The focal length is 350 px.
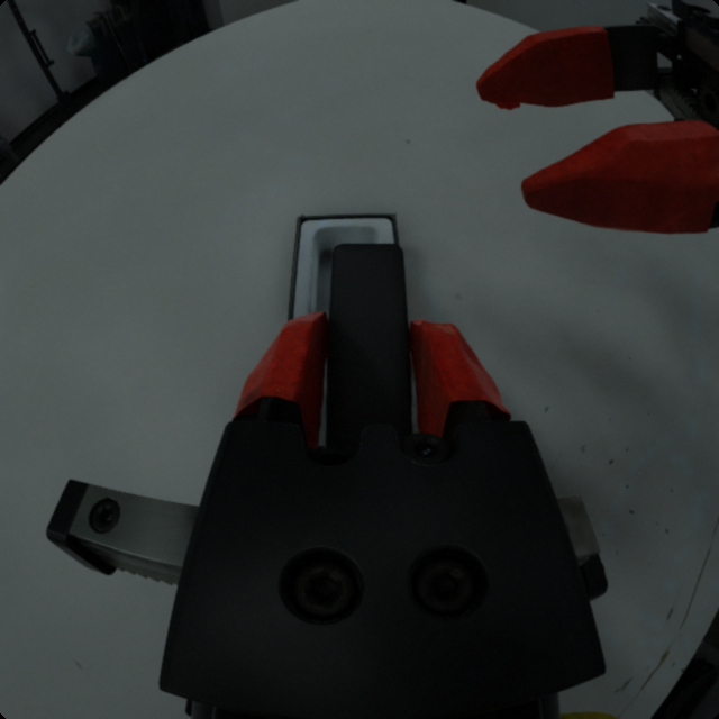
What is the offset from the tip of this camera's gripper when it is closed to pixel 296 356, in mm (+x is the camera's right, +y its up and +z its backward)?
(-16, -12, 41)

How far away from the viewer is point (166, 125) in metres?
0.220

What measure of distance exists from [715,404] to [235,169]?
1.183 ft

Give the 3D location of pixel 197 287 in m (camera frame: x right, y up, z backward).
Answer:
(-0.085, 0.038, -0.165)

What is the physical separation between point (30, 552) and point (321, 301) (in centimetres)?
22.5

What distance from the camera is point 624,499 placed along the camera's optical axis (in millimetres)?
130

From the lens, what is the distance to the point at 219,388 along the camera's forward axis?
0.148 meters

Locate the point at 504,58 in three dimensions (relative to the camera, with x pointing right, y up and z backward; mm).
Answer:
(49, 101, -79)

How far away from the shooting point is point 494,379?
151 millimetres

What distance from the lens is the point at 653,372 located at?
0.500 feet

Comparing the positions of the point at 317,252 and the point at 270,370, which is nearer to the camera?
the point at 270,370

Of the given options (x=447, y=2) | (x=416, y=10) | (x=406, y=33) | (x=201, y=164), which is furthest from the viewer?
(x=447, y=2)

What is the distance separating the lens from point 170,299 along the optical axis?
163 mm

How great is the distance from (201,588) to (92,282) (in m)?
0.221

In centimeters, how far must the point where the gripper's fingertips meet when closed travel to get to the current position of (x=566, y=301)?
12.3

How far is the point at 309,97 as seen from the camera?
0.739 feet

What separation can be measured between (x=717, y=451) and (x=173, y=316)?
1.118 feet

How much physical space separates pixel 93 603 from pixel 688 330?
0.393 metres

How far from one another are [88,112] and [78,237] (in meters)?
0.254

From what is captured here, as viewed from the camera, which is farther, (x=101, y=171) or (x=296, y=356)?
(x=101, y=171)

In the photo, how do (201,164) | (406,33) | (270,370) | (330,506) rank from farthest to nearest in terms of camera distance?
(406,33) > (201,164) > (270,370) > (330,506)

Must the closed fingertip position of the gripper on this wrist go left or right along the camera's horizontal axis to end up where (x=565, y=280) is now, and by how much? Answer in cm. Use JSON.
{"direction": "right", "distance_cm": 11.4}

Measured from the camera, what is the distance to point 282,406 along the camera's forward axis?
6.8 centimetres

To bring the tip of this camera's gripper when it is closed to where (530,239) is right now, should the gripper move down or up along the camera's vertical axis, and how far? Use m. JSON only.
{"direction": "up", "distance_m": 0.057}

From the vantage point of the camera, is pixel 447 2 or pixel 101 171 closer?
pixel 101 171

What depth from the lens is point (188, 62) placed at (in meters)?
0.272

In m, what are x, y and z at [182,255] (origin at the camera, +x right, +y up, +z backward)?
(-0.099, 0.058, -0.172)
